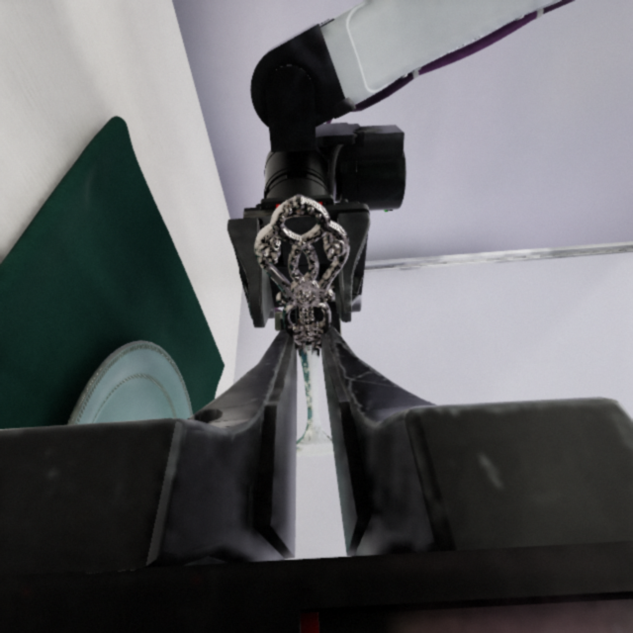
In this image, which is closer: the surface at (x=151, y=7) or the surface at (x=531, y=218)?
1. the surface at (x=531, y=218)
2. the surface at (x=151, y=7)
2. the surface at (x=151, y=7)
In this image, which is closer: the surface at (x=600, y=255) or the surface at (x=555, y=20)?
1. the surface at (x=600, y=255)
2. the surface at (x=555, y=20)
2. the surface at (x=555, y=20)
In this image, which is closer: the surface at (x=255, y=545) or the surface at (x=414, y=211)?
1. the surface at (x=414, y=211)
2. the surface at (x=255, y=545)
2. the surface at (x=255, y=545)
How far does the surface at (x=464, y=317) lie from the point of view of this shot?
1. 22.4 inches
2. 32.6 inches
2. 32.6 inches
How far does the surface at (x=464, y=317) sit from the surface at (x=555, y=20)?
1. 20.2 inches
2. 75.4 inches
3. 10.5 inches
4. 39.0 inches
1. 20.2 inches
